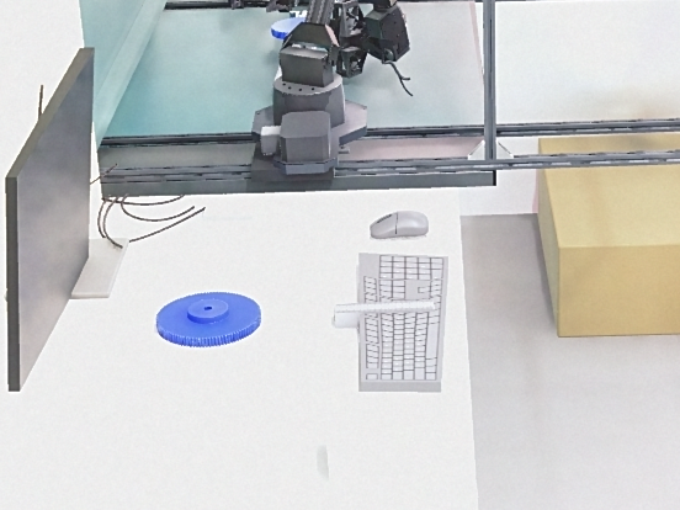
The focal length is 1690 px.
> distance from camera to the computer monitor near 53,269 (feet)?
7.8
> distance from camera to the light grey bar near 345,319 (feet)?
7.9
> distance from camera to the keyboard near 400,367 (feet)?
7.4
